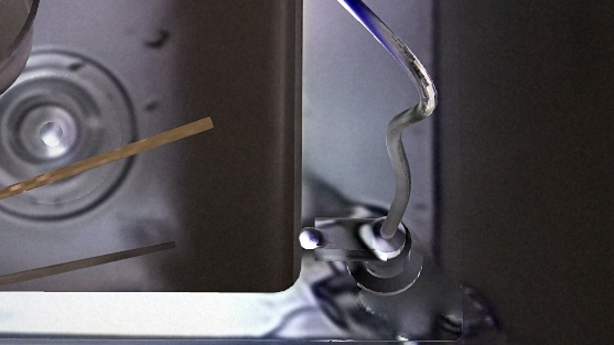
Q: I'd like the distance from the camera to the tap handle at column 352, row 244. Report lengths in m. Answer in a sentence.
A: The camera depth at the tap handle at column 352, row 244 is 1.22 m.
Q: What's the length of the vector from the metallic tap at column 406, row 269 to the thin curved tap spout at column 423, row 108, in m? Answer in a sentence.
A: The Euclidean distance from the metallic tap at column 406, row 269 to the thin curved tap spout at column 423, row 108 measures 0.20 m.
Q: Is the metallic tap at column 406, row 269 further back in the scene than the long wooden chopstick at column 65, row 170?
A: nope
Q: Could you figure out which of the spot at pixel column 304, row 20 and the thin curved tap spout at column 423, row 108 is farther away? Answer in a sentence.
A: Of the spot at pixel column 304, row 20 and the thin curved tap spout at column 423, row 108, the one with the larger depth is the spot at pixel column 304, row 20.
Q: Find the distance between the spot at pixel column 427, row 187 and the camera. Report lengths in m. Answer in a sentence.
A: The distance between the lens and the spot at pixel column 427, row 187 is 1.27 m.
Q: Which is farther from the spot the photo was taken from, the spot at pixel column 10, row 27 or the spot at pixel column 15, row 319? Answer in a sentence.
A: Given the spot at pixel column 10, row 27 and the spot at pixel column 15, row 319, the farther one from the lens is the spot at pixel column 10, row 27.
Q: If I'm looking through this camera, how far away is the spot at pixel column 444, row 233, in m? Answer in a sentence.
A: The distance from the camera to the spot at pixel column 444, row 233 is 1.26 m.
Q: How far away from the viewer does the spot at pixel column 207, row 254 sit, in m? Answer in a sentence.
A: Looking through the camera, the spot at pixel column 207, row 254 is about 1.47 m away.
